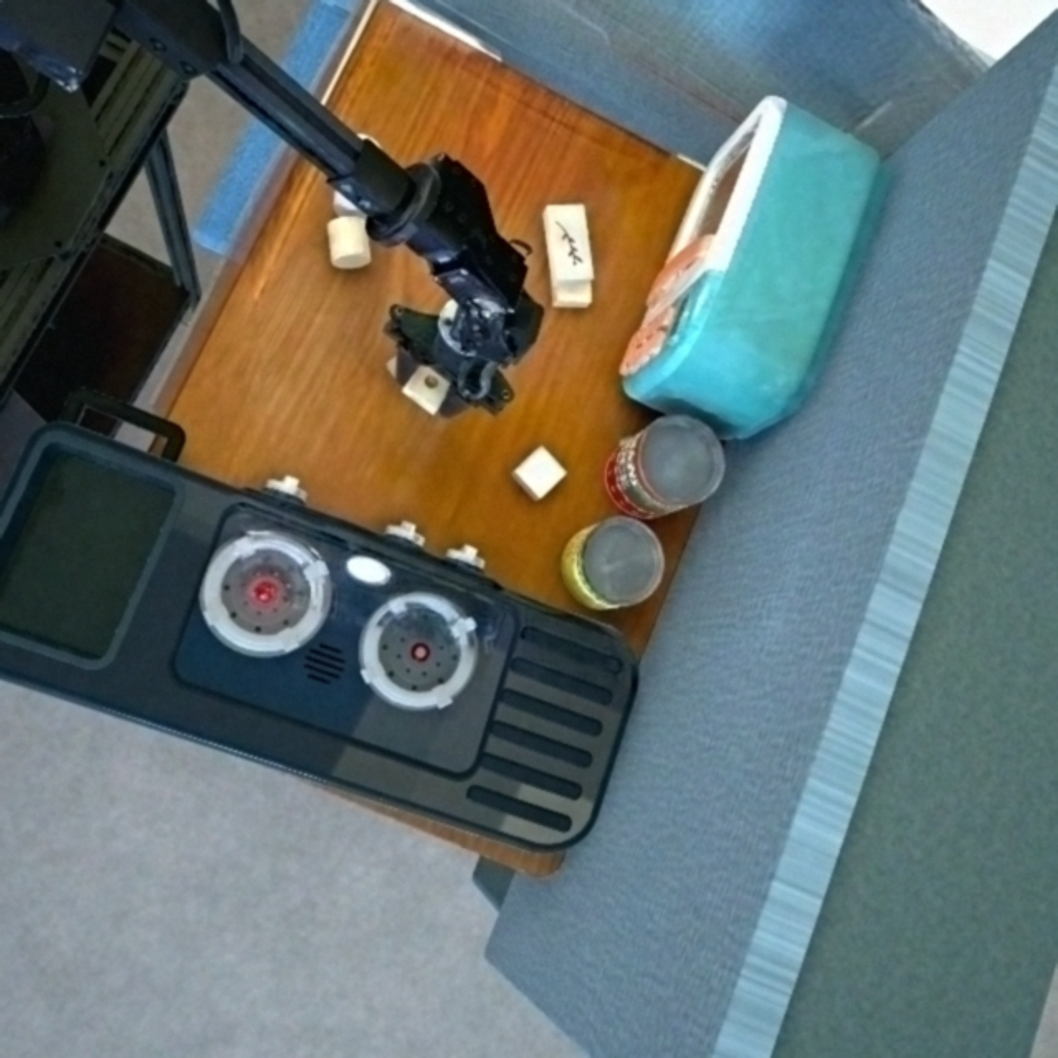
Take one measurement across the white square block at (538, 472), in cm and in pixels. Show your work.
Real size ≈ 3.3 cm
Opposite edges: (523, 487), (553, 459)
Size in the image = √((553 - 523)² + (487 - 459)²) = 41 px
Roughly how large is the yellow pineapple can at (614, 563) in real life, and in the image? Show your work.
Real size ≈ 8.1 cm
Opposite edges: (563, 580), (661, 548)
Size in the image = √((661 - 563)² + (580 - 548)²) = 103 px
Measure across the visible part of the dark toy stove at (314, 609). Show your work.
Real size ≈ 17.9 cm
Opposite edges: (264, 765), (344, 519)
Size in the image = √((344 - 264)² + (765 - 519)²) = 259 px
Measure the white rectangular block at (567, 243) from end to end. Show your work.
Real size ≈ 6.4 cm
Opposite edges: (562, 205), (573, 285)
Size in the image = √((573 - 562)² + (285 - 205)²) = 81 px
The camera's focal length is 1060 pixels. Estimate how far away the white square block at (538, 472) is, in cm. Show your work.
Distance from the camera = focal length · real size / size in the image = 1060 · 3.3 / 41 = 85.3 cm
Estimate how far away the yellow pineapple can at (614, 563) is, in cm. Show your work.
Distance from the camera = focal length · real size / size in the image = 1060 · 8.1 / 103 = 83.4 cm
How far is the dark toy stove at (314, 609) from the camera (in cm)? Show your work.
Distance from the camera = focal length · real size / size in the image = 1060 · 17.9 / 259 = 73.3 cm
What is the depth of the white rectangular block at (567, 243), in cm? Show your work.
Distance from the camera = focal length · real size / size in the image = 1060 · 6.4 / 81 = 83.8 cm
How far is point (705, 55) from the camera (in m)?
0.98
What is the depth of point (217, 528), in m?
0.73
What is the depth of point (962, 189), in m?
0.66
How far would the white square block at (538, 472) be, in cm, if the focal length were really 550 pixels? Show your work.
Distance from the camera = focal length · real size / size in the image = 550 · 3.3 / 41 = 44.3 cm
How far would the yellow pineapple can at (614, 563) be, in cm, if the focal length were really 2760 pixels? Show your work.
Distance from the camera = focal length · real size / size in the image = 2760 · 8.1 / 103 = 217.0 cm
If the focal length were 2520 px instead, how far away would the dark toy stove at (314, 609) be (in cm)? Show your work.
Distance from the camera = focal length · real size / size in the image = 2520 · 17.9 / 259 = 174.2 cm
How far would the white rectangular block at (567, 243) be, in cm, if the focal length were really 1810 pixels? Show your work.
Distance from the camera = focal length · real size / size in the image = 1810 · 6.4 / 81 = 143.0 cm
